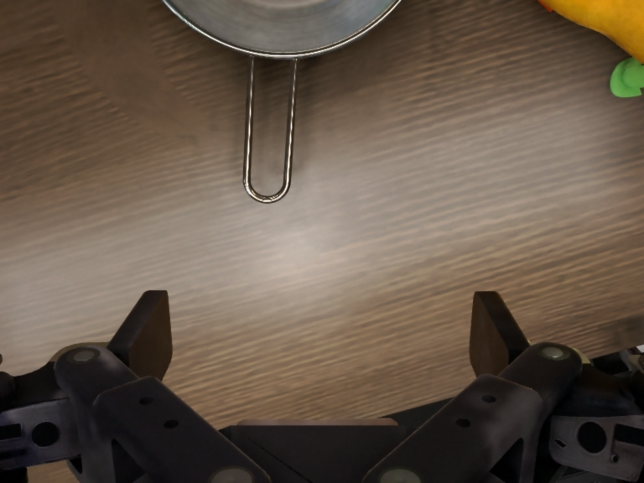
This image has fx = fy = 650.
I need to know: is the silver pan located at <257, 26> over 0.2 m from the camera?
Yes
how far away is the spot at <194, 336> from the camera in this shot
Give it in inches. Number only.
14.4
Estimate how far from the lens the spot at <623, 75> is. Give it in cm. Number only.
31.9
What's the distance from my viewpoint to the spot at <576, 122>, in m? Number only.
0.329
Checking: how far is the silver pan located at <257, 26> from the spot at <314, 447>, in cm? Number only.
23.3
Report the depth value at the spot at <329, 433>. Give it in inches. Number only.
4.6
